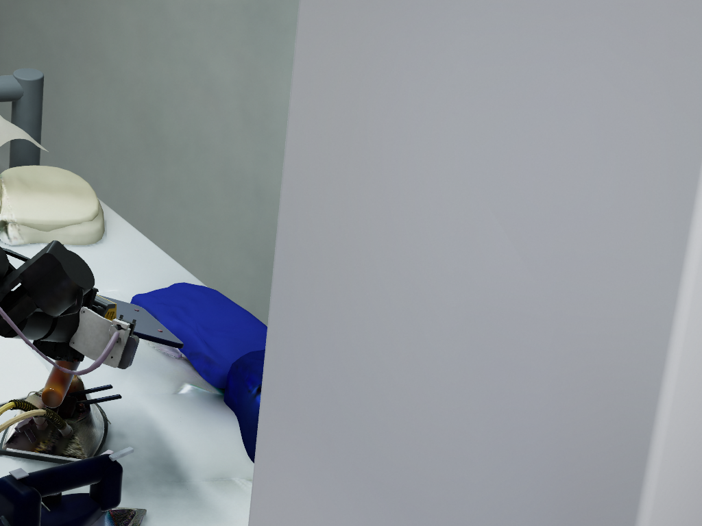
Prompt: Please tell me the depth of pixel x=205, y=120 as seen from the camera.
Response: 440 cm

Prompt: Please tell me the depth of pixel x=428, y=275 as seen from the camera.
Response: 181 cm

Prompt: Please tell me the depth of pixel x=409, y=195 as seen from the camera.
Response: 181 cm

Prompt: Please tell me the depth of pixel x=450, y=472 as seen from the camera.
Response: 183 cm

